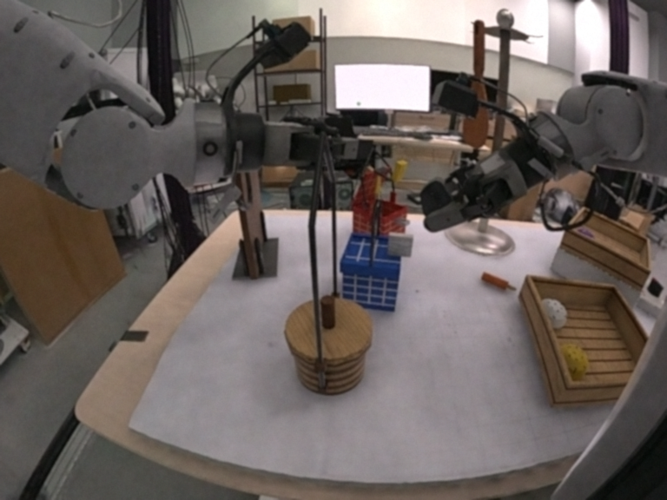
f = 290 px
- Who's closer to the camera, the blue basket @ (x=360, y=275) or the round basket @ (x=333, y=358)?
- the round basket
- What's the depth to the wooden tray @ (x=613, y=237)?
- 16.5 inches
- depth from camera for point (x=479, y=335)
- 12.5 inches
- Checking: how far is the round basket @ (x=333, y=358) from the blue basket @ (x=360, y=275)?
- 5.4 inches
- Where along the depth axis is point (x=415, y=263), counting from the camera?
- 18.2 inches
